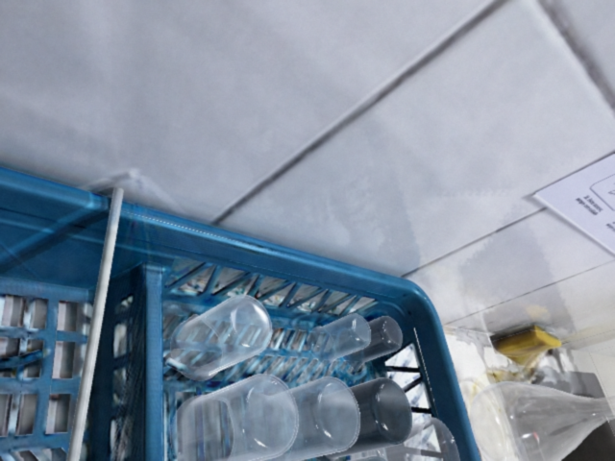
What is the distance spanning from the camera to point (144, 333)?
26.8 cm

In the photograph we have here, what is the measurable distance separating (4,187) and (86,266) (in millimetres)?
72

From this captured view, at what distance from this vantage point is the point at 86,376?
21.8cm

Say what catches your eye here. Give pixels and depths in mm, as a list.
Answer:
- long thin rod (110, 239): 239 mm
- clear beaker (205, 334): 291 mm
- yellow sponge (505, 343): 680 mm

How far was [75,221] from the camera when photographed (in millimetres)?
247

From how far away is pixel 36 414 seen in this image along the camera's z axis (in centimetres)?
24.4

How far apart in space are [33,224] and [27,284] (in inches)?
1.99

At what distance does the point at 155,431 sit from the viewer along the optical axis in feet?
0.808

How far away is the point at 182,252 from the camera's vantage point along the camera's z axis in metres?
0.291

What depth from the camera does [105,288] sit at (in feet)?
0.761

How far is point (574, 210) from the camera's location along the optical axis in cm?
36.4

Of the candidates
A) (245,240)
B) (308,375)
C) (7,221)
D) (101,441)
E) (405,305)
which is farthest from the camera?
(405,305)

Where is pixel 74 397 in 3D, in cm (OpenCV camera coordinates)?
(-12.8, 9.2, 26.1)

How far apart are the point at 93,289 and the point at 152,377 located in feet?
0.245

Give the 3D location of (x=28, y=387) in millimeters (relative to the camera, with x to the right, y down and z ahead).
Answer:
(-146, 82, 247)

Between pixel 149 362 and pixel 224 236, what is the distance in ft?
0.277

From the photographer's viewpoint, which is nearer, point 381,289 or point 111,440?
point 111,440

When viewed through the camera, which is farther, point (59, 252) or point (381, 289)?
point (381, 289)
